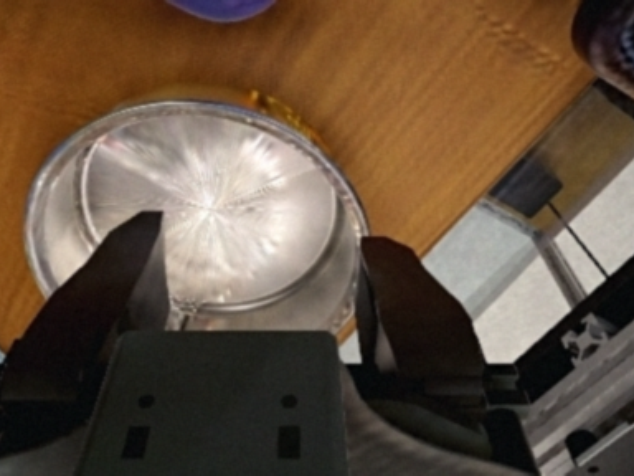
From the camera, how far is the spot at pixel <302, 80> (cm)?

17.4 centimeters

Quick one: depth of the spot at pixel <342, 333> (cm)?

23.2 centimeters

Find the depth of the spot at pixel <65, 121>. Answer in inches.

7.0 inches

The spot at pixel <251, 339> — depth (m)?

0.076 meters

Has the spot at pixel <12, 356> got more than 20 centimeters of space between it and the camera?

no

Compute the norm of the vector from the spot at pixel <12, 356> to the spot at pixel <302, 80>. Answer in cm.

10.9 centimeters

